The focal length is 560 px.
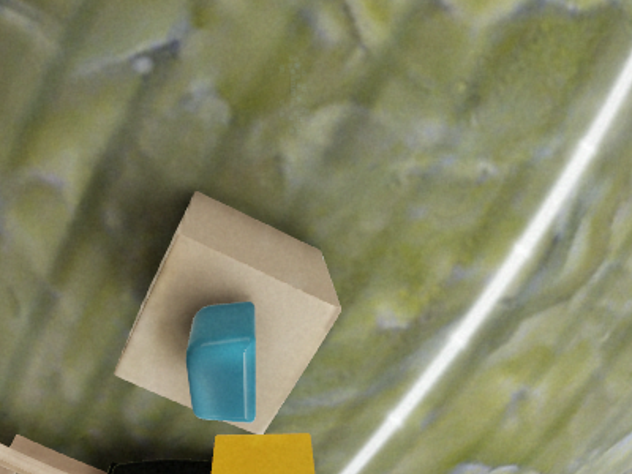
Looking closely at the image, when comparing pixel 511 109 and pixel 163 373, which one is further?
pixel 511 109

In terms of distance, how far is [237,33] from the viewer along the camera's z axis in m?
0.212

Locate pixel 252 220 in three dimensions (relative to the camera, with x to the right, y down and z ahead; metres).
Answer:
(-0.027, -0.007, 0.231)

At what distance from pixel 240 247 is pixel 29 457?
163 millimetres

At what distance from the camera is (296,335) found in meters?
0.190

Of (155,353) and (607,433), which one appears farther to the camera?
(607,433)

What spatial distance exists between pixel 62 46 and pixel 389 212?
157mm

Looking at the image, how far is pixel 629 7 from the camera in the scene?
0.225 meters

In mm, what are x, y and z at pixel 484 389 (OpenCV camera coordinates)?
(90, 80, 280)

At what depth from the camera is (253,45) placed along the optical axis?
0.214 meters

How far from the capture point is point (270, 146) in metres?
0.228

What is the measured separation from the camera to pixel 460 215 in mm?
247

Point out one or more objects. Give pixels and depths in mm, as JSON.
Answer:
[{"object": "teal toy block", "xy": [218, 359], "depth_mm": 156}]

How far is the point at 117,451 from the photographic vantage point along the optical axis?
0.268 m

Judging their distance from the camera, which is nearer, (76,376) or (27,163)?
(27,163)

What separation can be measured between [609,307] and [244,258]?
0.679 feet

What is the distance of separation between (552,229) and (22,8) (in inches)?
10.23

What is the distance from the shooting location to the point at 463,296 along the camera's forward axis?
10.26 inches
